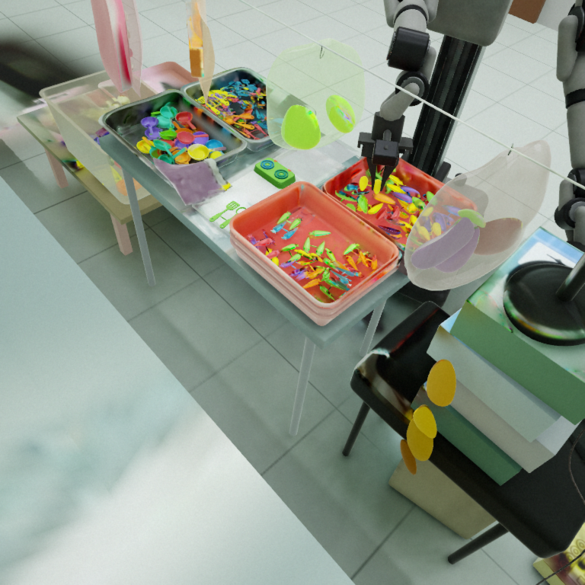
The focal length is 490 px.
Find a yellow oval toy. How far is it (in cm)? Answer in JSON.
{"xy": [423, 435], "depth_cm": 81.1}
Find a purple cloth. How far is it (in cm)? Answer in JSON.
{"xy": [190, 182], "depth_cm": 100.3}
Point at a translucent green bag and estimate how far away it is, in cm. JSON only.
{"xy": [311, 80], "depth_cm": 61.8}
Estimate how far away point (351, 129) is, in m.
0.706
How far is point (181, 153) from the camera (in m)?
1.076
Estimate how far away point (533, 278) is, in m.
0.641
